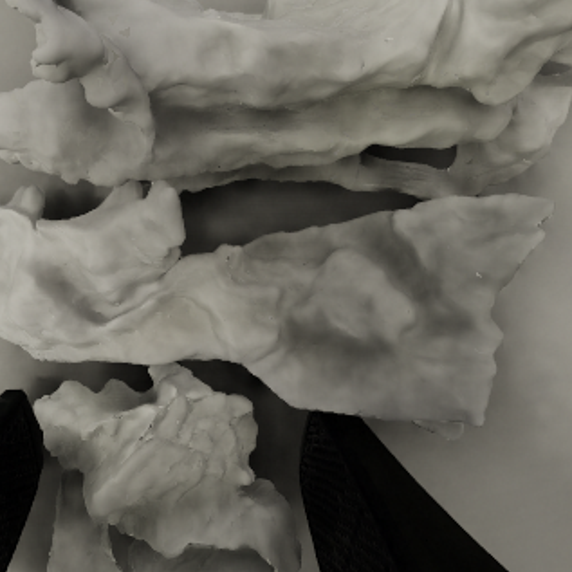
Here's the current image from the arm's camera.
Which sits closer to the camera, the point at [249, 515] or the point at [287, 479], in this frame?
(A) the point at [249, 515]
(B) the point at [287, 479]
(A)
Check the photo: how much farther is the point at [105, 544] than the point at [74, 125]?
(A) 3.8 centimetres
(B) 2.2 centimetres
(B)
how far away is the white waste paper at pixel [179, 507] from the point at [287, 479]
(A) 1.8 centimetres
(B) 1.0 centimetres
(C) 0.6 centimetres
(D) 3.0 centimetres
(D)
I want to know how far the white waste paper at pixel [179, 507] is from the camera.
(A) 5.3 centimetres
(B) 7.7 centimetres
(B)
